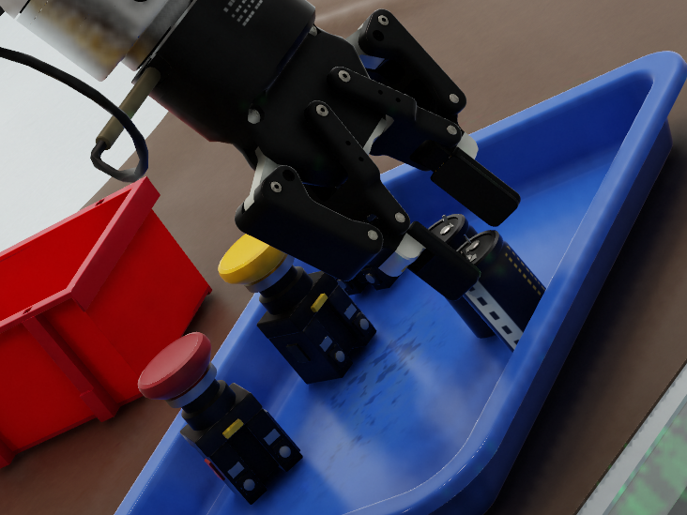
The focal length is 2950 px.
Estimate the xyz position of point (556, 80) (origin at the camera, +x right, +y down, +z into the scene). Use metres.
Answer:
(0.115, -0.096, 1.588)

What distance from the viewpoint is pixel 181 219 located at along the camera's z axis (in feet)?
5.988

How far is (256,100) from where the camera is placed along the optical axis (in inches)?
49.74

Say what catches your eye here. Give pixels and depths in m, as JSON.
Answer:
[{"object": "red bin", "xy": [126, 294], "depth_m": 1.615}]

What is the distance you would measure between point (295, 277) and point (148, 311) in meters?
0.215

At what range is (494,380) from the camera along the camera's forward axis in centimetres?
131.6

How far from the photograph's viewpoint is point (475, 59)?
1.704m

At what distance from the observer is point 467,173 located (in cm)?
131.2

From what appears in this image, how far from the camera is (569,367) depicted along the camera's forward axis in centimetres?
128.6

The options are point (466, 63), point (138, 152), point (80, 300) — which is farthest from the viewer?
point (466, 63)

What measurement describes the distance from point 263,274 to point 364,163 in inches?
6.42

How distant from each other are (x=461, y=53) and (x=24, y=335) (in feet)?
1.039

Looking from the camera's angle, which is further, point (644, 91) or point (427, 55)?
point (644, 91)

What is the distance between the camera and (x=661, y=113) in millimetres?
1358

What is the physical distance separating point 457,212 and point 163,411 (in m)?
0.201

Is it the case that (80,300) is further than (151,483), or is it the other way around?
(80,300)

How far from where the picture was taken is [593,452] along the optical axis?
1205mm

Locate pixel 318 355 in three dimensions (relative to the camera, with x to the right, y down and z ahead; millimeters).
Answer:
(-12, 47, 1429)
